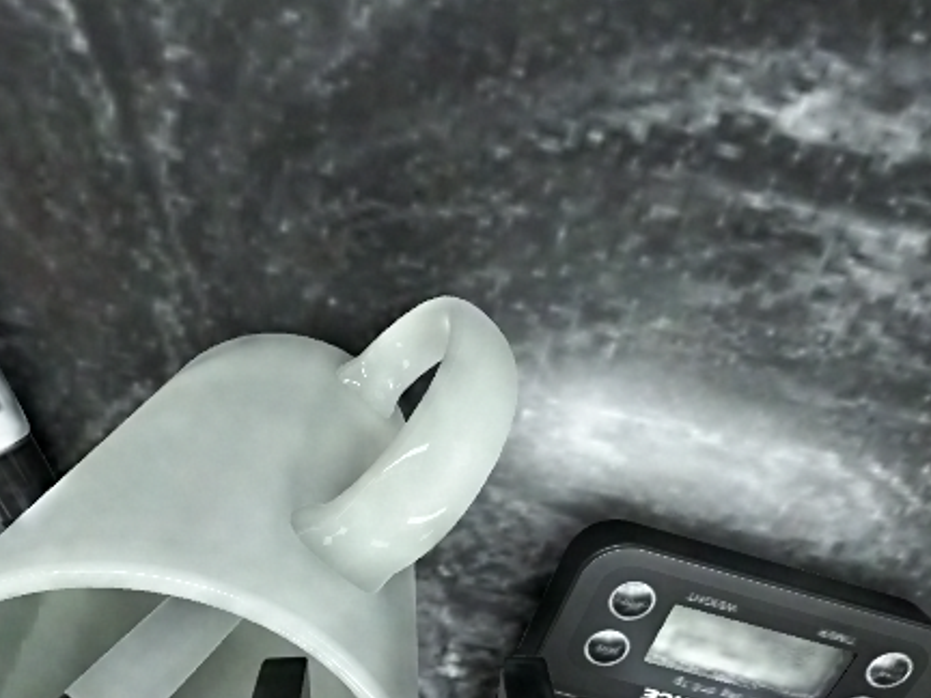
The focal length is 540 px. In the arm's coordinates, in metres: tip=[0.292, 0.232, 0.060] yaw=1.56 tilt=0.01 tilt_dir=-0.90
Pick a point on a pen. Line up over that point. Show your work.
Pen: at (162, 666)
Going straight down, the gripper lands at: (406, 450)
Gap right in the image ≈ -0.044 m
Gap up in the image ≈ 0.000 m
Image right, in the arm's axes = (cos(yaw), sin(yaw)) = (cos(1.56), sin(1.56)) = (0.011, 1.000)
Image up, in the arm's axes = (-sin(yaw), cos(yaw)) = (-1.000, 0.011)
Move = gap right × image right + gap up × image up = -0.044 × (0.011, 1.000) + 0.000 × (-1.000, 0.011) = (0.000, -0.044) m
New position = tip + move = (0.292, 0.232) + (0.000, -0.044) = (0.292, 0.188) m
Length of the move = √(0.000² + (-0.044)²) = 0.044 m
Lined up before moving (within 0.02 m)? 0.044 ≥ 0.02, so no
